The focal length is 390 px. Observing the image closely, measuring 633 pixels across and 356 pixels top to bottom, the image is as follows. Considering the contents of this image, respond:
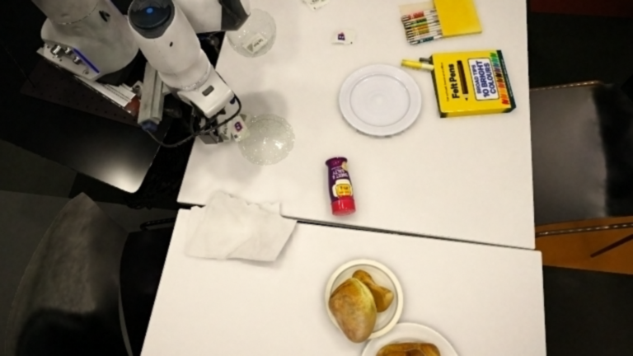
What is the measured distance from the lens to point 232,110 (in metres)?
0.929

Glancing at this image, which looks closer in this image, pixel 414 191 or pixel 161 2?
pixel 161 2

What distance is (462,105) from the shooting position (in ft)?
2.885

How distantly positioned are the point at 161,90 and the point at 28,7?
0.673m

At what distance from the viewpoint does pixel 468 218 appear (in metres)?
0.805

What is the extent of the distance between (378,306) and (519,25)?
76.6cm

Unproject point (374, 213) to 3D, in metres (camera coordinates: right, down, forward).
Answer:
(0.122, 0.073, 0.821)

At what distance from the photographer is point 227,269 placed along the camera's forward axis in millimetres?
797

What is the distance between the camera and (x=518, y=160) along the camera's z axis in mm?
844

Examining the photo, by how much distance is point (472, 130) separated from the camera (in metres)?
0.875

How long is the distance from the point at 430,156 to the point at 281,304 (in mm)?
443

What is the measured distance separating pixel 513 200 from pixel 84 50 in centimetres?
95.1

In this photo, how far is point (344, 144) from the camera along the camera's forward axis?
2.890 feet

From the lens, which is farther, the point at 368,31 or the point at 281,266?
the point at 368,31

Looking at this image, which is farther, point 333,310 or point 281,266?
point 281,266

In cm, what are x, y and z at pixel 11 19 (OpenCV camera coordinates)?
(-82.1, -42.7, 105.2)

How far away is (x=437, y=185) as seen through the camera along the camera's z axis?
834 mm
